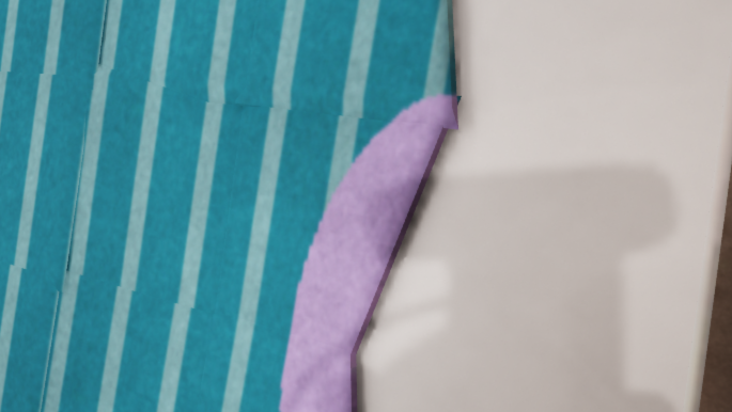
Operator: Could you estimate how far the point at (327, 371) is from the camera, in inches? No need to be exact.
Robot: 7 inches
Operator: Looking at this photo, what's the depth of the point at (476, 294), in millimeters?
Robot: 173 millimeters
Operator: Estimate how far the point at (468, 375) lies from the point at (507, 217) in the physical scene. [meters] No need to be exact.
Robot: 0.05 meters
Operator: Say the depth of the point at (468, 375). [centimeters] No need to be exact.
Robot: 17 centimeters
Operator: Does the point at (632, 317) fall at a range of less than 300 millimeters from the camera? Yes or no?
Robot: Yes
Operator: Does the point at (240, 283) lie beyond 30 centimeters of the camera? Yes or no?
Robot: No
